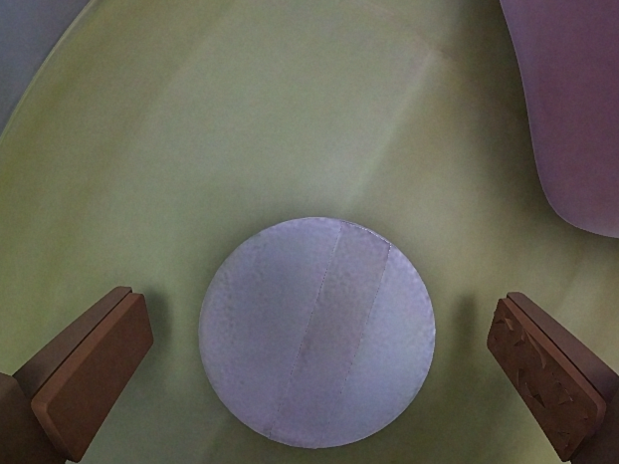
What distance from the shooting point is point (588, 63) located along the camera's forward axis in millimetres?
50

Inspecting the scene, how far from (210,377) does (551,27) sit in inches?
4.80

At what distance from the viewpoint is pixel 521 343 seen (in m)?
0.05

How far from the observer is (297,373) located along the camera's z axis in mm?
73

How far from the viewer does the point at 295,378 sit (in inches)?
2.87

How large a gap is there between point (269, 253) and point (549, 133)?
7.7 cm

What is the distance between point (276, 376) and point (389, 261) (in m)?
0.04

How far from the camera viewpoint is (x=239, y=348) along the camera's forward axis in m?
0.07

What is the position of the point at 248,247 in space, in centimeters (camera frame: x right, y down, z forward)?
(-1.4, 0.3, 7.8)

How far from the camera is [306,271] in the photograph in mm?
76

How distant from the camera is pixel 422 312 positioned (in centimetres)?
7.5

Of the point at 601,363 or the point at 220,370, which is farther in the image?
the point at 220,370

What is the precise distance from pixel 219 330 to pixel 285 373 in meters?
0.02

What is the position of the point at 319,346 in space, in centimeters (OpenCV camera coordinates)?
(0.2, 2.5, 7.3)

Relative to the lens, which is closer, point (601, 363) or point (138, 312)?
point (601, 363)

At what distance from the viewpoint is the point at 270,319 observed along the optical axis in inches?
2.95
